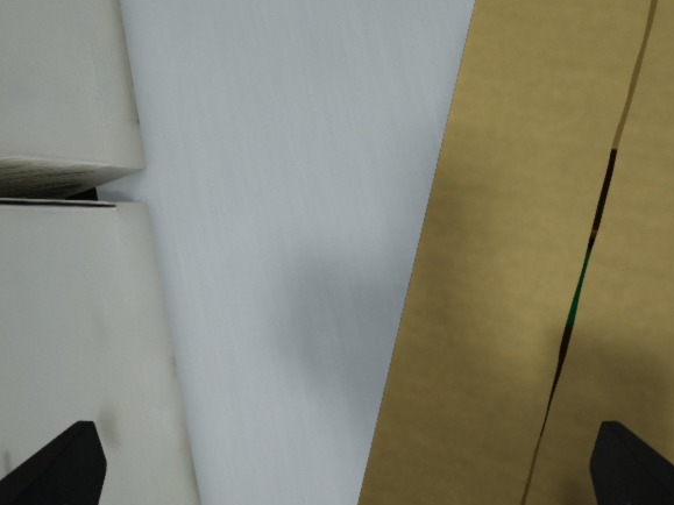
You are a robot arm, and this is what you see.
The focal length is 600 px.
**Question:** Check whether the distance from the camera to pixel (35, 26) is below 0.82m.
**Answer:** yep

**Question:** If I'm looking through this camera, how far away is pixel (28, 223)?
**Answer:** about 0.325m

**Question:** Depth of pixel (511, 303) from the viewer?
**Answer:** about 0.190m

**Question:** I'm wondering how far pixel (539, 85) is from pixel (93, 177).
**Answer:** about 0.309m

